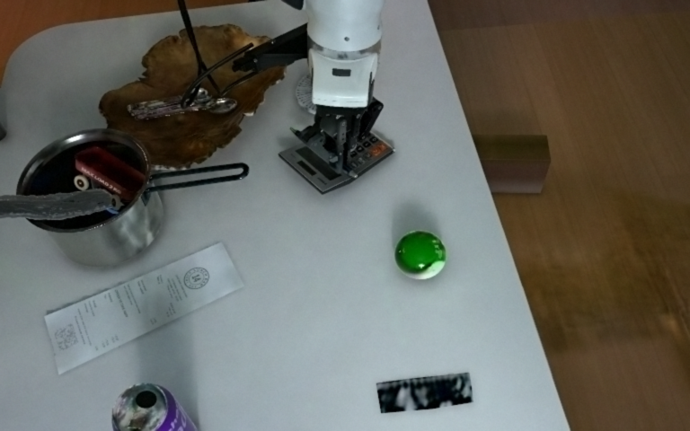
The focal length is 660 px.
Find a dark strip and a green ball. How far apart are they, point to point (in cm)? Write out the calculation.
Dark strip: pixel (449, 388), depth: about 77.3 cm
Green ball: pixel (412, 259), depth: about 82.8 cm
Gap across the image: about 15.3 cm
Depth gap = 82.8 - 77.3 = 5.5 cm
Distance = sqrt(gap across the image^2 + depth gap^2) = sqrt(15.3^2 + 5.5^2) = 16.3 cm
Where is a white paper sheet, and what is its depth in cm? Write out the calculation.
Location: (120, 321)
Edge pixels: (52, 345), (230, 259)
Size in pixels = sqrt((230 - 52)^2 + (345 - 259)^2) = 198 px
Actual size: about 24.6 cm
Distance from the camera = focal length * actual size / size in pixels = 660 * 24.6 / 198 = 82.0 cm
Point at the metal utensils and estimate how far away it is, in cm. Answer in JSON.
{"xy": [223, 106], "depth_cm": 104.3}
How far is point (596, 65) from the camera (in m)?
2.138
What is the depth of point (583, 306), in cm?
163.8
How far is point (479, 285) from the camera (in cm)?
85.4
